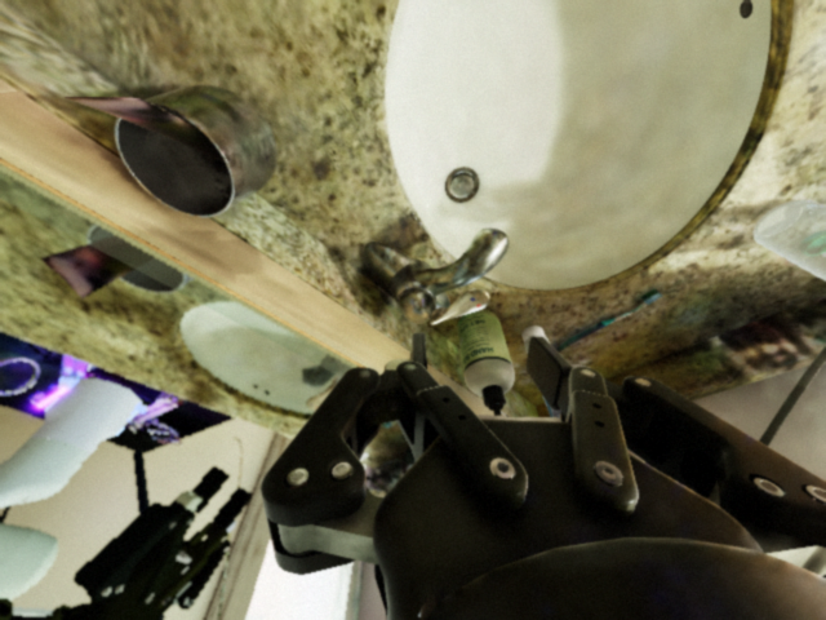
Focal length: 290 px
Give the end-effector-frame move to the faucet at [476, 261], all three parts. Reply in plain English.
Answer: The TCP reaches the faucet at [476, 261] after a tool-frame translation of 27 millimetres right, 25 millimetres up and 148 millimetres forward.
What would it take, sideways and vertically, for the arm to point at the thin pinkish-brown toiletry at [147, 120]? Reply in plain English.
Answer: For a straight-on approach to the thin pinkish-brown toiletry at [147, 120], shift the end effector 213 millimetres left and 132 millimetres up.
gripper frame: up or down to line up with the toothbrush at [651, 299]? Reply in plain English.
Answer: For pointing at the toothbrush at [651, 299], the required vertical shift in gripper coordinates is down.
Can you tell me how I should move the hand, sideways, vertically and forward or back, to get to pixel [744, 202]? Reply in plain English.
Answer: Using the gripper's own axes, the move from the fingertips to pixel [744, 202] is 343 millimetres right, 85 millimetres up and 211 millimetres forward.
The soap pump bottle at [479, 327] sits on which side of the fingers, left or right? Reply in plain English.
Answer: Horizontally, the soap pump bottle at [479, 327] is offset from the gripper to the right.
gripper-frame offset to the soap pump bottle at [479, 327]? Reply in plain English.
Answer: Using the gripper's own axes, the move from the fingertips to the soap pump bottle at [479, 327] is 54 millimetres right, 84 millimetres down and 232 millimetres forward.
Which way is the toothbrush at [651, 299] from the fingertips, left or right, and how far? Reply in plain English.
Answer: Measured sideways from the fingers, the position of the toothbrush at [651, 299] is 305 millimetres right.
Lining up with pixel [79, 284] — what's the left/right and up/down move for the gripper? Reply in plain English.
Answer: The alignment correction needed for pixel [79, 284] in the end effector's frame is 252 millimetres left and 30 millimetres up.
